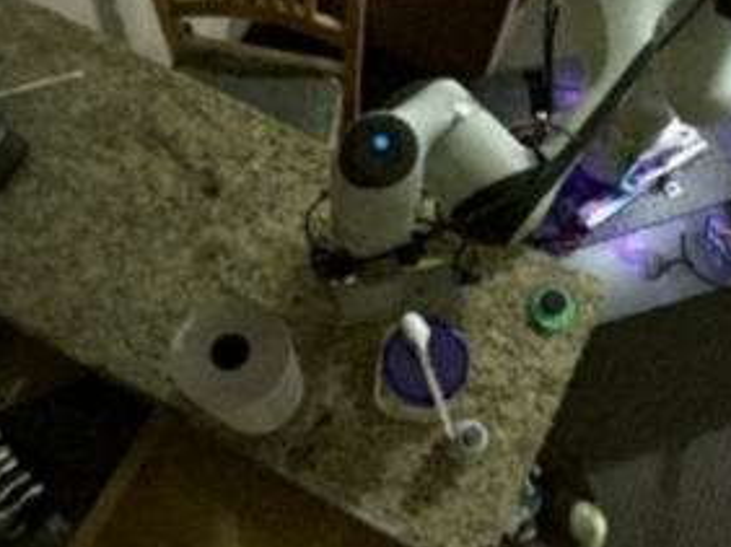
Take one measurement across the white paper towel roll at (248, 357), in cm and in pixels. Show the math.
Physical size ~ 12.7 cm
Edges: (199, 407), (282, 324)
Size in the image = sqrt((282 - 199)**2 + (407 - 324)**2) = 117 px
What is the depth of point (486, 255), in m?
1.150
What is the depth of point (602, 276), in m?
1.398
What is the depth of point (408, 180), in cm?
60.3
